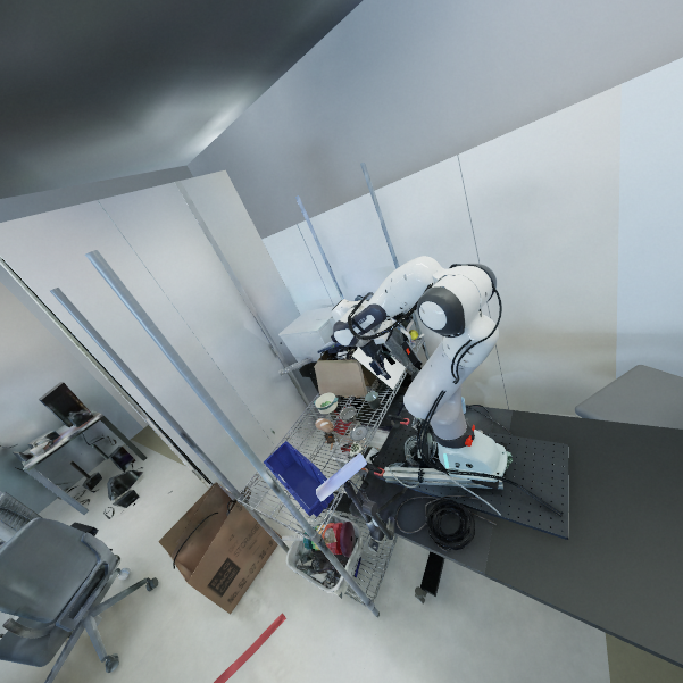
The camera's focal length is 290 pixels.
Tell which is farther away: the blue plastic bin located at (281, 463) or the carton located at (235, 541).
the carton
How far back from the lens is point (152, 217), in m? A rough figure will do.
1.7 m
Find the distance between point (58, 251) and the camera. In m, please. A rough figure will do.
1.4 m
